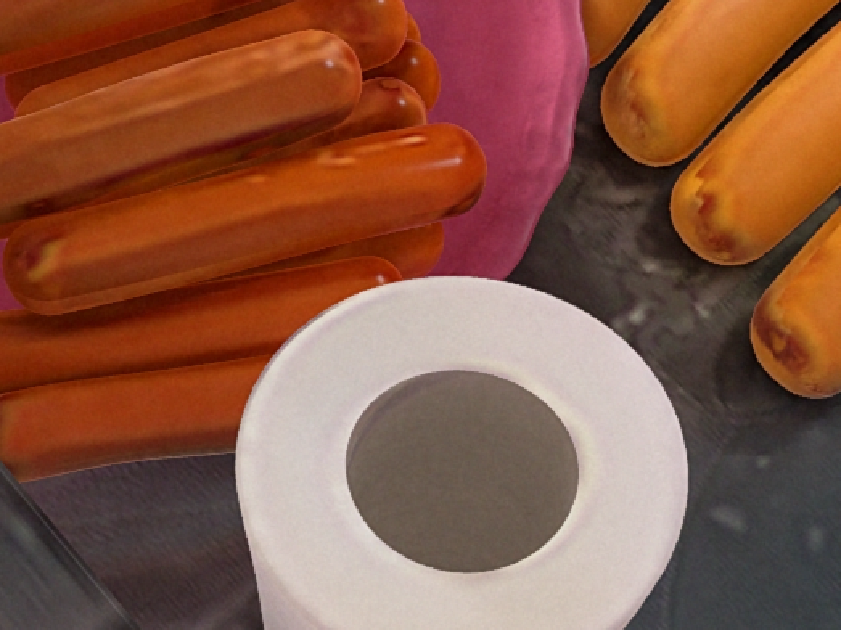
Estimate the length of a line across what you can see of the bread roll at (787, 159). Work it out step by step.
Actual size ≈ 3.2 cm
Edges: (741, 109), (824, 199)
Apparent size = √((824 - 741)² + (199 - 109)²) = 122 px
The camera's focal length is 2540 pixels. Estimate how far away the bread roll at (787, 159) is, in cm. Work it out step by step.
Depth = focal length × actual size / apparent size = 2540 × 3.2 / 122 = 66.6 cm
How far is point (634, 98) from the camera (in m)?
0.669
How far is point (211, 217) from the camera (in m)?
0.609
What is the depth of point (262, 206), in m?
0.612
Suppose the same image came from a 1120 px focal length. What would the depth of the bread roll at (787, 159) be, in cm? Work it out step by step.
Depth = focal length × actual size / apparent size = 1120 × 3.2 / 122 = 29.4 cm
